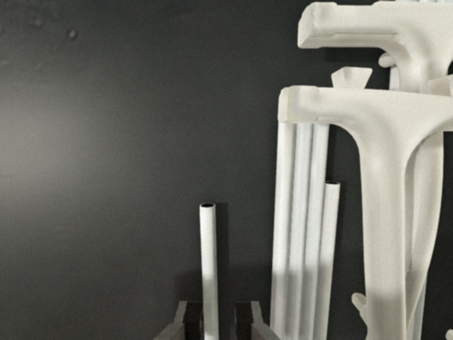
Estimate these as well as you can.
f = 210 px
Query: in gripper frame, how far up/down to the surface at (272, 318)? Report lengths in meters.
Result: Down 0.014 meters.
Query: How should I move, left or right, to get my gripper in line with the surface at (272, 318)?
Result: Right.
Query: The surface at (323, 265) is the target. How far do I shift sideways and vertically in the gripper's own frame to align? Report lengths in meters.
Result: Right 0.067 meters / up 0.025 meters.
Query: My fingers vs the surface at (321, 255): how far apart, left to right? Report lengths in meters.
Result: Right 0.066 meters.
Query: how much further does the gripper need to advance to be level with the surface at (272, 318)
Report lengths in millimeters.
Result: About 8 millimeters.
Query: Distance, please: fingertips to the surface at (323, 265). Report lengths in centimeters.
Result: About 7.2 centimeters.
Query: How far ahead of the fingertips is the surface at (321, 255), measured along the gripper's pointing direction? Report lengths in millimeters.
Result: About 8 millimeters.
